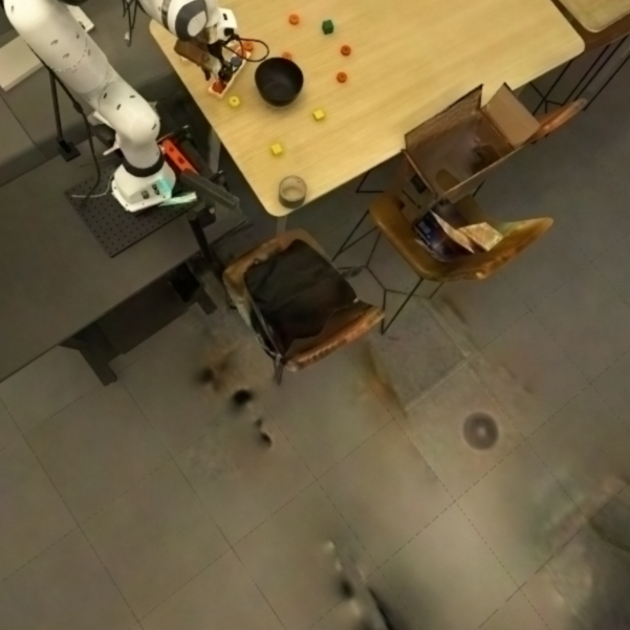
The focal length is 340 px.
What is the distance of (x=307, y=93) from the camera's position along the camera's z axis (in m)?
1.307

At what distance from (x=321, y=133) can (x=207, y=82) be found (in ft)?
1.490

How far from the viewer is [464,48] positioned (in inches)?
57.16

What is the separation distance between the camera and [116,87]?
0.863m

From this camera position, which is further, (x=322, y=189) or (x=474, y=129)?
(x=474, y=129)

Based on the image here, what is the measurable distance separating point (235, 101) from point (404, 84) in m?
0.642

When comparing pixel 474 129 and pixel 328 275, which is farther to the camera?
pixel 474 129

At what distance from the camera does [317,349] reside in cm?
113.8

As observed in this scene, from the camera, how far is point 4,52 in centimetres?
140.6

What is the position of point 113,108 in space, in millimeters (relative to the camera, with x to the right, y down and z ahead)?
(-516, -530, 860)

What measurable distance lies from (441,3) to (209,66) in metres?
1.063

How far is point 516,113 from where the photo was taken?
1322mm

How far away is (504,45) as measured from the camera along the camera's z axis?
148.4 centimetres

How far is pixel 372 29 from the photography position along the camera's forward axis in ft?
4.625

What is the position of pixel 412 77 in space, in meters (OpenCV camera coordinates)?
(0.362, -0.910, 1.387)

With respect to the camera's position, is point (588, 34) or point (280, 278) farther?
point (588, 34)

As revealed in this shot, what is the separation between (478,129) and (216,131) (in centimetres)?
101.9

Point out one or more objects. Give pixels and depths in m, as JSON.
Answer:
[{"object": "brown seat", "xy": [515, 245], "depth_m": 1.321}, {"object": "cardboard box", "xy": [474, 145], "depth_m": 1.497}, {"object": "small box", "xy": [485, 238], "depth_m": 1.305}, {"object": "black bowl", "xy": [272, 84], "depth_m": 1.290}]
